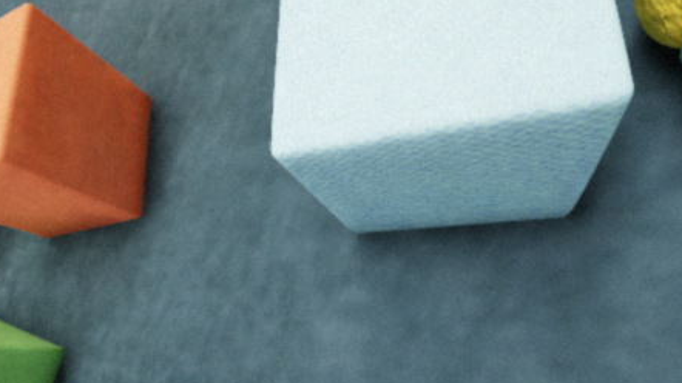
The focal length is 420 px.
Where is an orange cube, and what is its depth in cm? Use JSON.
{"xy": [17, 79], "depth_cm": 15.6}
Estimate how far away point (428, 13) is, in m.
0.090
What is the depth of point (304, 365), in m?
0.153
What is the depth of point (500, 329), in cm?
13.1
